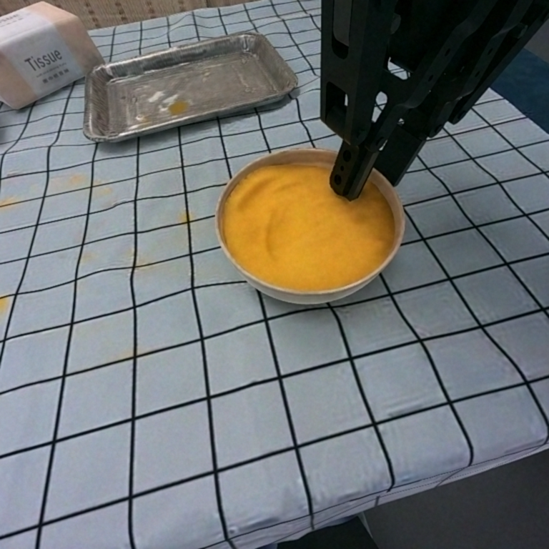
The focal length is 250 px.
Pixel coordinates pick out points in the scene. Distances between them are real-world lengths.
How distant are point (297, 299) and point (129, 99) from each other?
374 mm

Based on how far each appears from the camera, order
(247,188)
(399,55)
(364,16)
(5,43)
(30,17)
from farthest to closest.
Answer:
(30,17) > (5,43) > (247,188) > (399,55) > (364,16)

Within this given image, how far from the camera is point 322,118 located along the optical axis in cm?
12.9

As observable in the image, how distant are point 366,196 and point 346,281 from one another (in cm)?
6.8

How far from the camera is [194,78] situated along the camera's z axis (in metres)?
0.35

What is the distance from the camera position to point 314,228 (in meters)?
0.16

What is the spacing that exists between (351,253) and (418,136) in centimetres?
8.8

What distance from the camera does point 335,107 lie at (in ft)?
0.40

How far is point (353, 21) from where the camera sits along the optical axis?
0.09 meters

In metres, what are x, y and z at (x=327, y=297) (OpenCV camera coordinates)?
(0.028, 0.012, 0.135)

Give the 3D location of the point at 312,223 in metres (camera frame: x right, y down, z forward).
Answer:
(0.025, -0.034, 0.167)

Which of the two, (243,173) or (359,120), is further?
(243,173)

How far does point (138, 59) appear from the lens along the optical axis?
1.174ft

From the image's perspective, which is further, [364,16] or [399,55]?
[399,55]

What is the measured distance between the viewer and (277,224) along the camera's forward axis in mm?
174

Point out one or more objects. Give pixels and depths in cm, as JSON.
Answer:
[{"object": "silver metal tray", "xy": [211, 87], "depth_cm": 33.8}]

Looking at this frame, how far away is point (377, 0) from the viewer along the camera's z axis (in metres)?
0.08

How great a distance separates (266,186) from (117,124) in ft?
0.84
